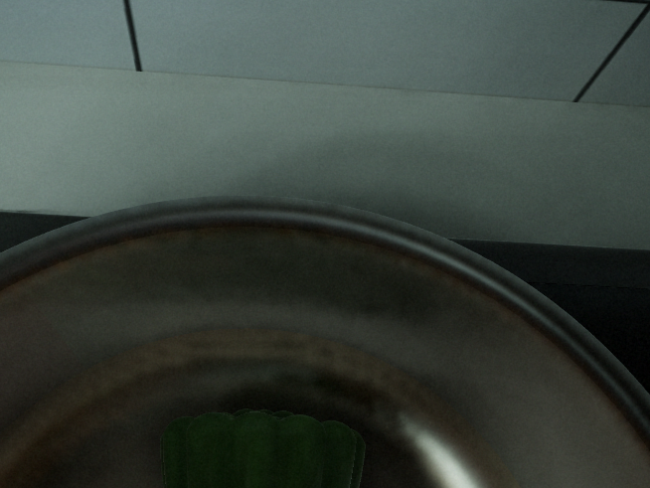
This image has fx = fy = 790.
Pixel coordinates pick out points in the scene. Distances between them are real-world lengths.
Prompt: What is the distance between the spot at pixel (380, 83) and the spot at pixel (409, 313), measured point to point?
Response: About 2.9 inches

Prompt: What is the distance between the spot at pixel (188, 237) and the spot at pixel (581, 359), measured point to point?
Response: About 2.1 inches

Prompt: What is the distance between the spot at pixel (359, 144) and the spot at pixel (463, 283), measured point to point?
Response: About 2.9 inches

Prompt: Looking at this photo, what's the depth of the spot at pixel (581, 359)?
Response: About 4.0 inches

Prompt: What's the camera depth reading for the spot at pixel (409, 313)?
Response: About 4.7 inches

Prompt: Tell me the distance from the viewpoint to the spot at pixel (463, 283).
Response: About 4.1 inches

Prompt: Which is nearer to the camera, would you say: the spot at pixel (564, 258) or the spot at pixel (188, 237)?
Response: The spot at pixel (188, 237)

Prompt: From the camera, how far is the spot at pixel (380, 83)?
Response: About 6.9 inches

